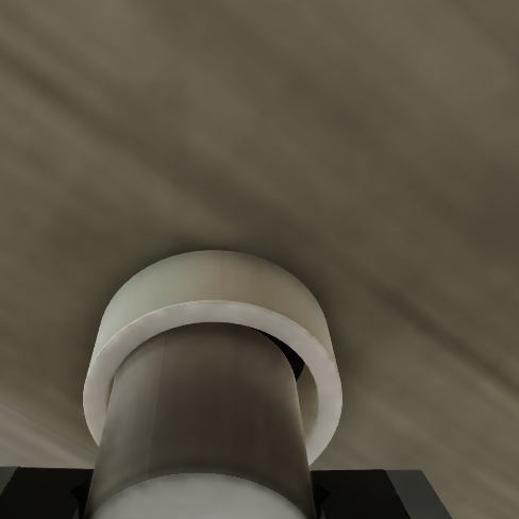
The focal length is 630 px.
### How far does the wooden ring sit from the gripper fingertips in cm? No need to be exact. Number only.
3

